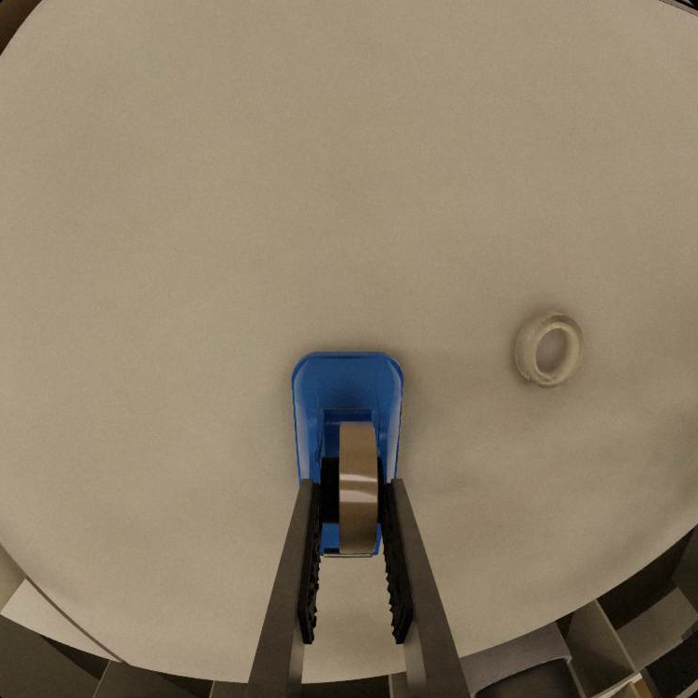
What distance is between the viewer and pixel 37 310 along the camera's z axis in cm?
15.7

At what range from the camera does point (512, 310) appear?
0.163 m

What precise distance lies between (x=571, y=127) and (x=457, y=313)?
13.3 centimetres

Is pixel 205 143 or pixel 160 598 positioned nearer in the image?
pixel 205 143

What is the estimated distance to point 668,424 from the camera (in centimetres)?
18.8

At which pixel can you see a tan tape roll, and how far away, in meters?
[356,436], 0.112 meters

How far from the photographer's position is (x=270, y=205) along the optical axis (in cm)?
14.7

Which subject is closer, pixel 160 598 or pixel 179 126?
pixel 179 126

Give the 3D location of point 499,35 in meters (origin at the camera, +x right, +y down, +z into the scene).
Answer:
(0.086, -0.177, 0.118)

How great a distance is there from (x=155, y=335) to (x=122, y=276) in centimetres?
3.9

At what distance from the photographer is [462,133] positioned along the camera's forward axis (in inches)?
5.42

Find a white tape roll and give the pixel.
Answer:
(572, 336)

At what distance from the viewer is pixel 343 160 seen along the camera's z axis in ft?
0.466

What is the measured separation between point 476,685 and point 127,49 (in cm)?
71.7

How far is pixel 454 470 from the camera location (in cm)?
18.9

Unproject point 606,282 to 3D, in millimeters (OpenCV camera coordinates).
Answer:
(154, -40, 158)

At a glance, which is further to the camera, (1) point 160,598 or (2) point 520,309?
(1) point 160,598

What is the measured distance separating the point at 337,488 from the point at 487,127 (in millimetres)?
179

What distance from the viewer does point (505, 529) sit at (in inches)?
8.11
